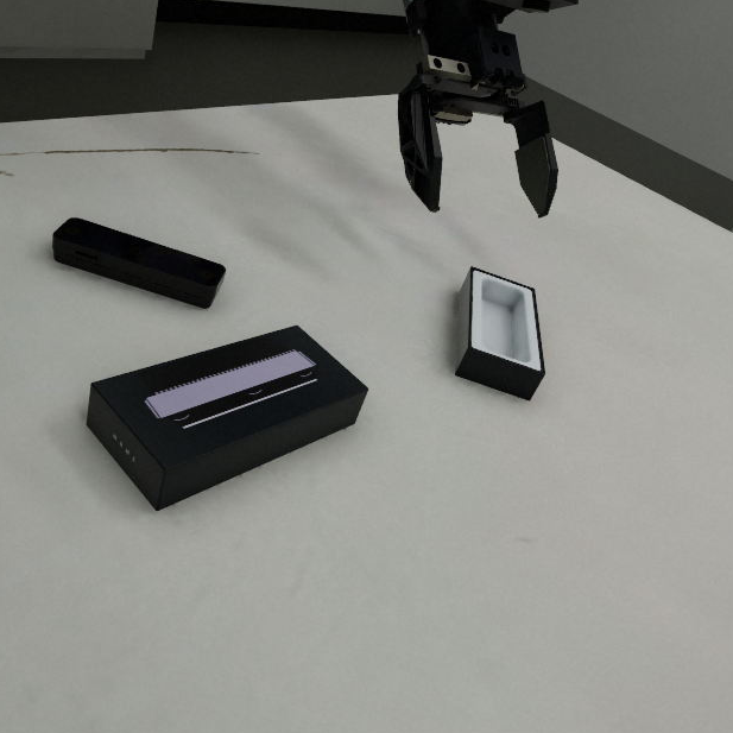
1. Estimate how far from the lens the spot at <347, 423> is. Answer in a sentence.
The camera is separated from the spot at <347, 423> by 34.8 cm.
2. Looking at this photo, is the spot at <429, 68> or the black box lid at <247, 428> farther from where the picture was taken? Answer in a sentence.
Seen from the camera, of the spot at <429, 68> and the black box lid at <247, 428> the further one is the spot at <429, 68>.
3. Straight-line distance, the black box lid at <247, 428> to the spot at <99, 412>? Answer in a sentence.
As the crow flies, the black box lid at <247, 428> to the spot at <99, 412> is 5.9 cm.
4. What's the z-distance of the spot at <409, 149> from the camera? Answer in a sentence.
The z-distance from the camera to the spot at <409, 149> is 43.7 cm.
5. The spot at <99, 412> nearer to the lens than the spot at <200, 284>? Return a boolean.
True
